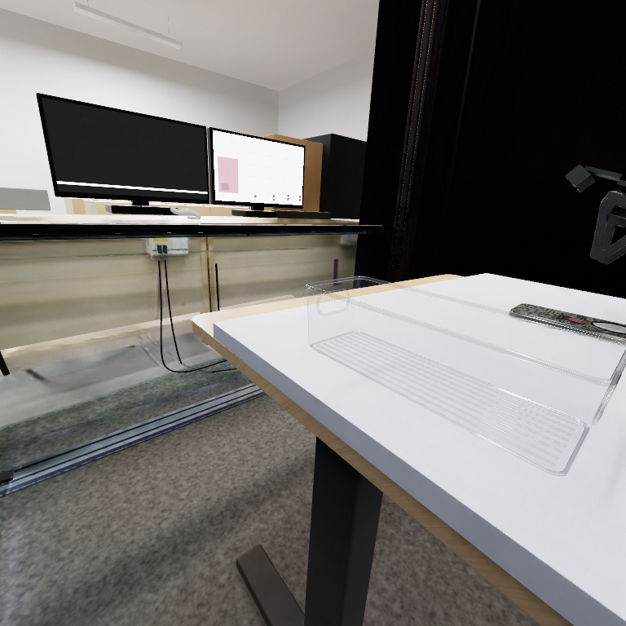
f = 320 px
Which one is less deep in the scene, the clear plastic bin at (x=390, y=332) or the spot at pixel (x=512, y=116)? Return JSON.
Answer: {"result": "clear plastic bin at (x=390, y=332)"}
I want to know how far the spot at pixel (x=298, y=562) is from the camera. [cm] Roughly is fine. Return JSON.
Answer: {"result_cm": 69}
Guess how far the spot at pixel (x=116, y=290) is from the lens. [cm] Roughly is fine. Return JSON.
Answer: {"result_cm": 135}
What distance separates the clear plastic bin at (x=390, y=332) from the spot at pixel (x=454, y=57) (cm)? Roughly is fine. Return JSON.
Answer: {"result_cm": 186}
How far is the spot at pixel (x=130, y=542) from where the picture was taken (cm)? Roughly is fine. Return JSON.
Answer: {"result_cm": 72}
how far apart the spot at pixel (x=130, y=542) and the spot at pixel (x=243, y=483)
[cm] Roughly is fine. Return JSON.
Answer: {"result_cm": 28}
Is the spot at pixel (x=454, y=57) in excess of 110 centimetres from the lens? Return JSON.
Answer: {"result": true}
